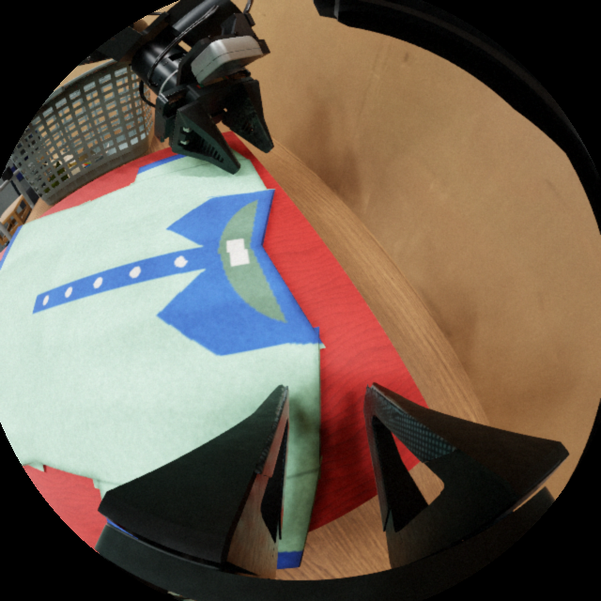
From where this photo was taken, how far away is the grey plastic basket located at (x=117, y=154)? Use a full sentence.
The distance from the camera to the grey plastic basket located at (x=117, y=154) is 12.6 inches.
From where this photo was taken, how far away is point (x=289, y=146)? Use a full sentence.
The distance from the camera to point (x=289, y=146) is 15.4 inches.
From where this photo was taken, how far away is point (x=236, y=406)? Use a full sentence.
The distance from the camera to point (x=236, y=406) is 3.7 inches.
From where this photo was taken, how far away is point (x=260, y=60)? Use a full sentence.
The distance from the camera to point (x=260, y=60) is 12.1 inches.
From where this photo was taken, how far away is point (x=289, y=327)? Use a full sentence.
The distance from the camera to point (x=289, y=327) is 4.6 inches.
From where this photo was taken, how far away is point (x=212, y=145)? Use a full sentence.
The distance from the camera to point (x=212, y=145) is 5.9 inches.
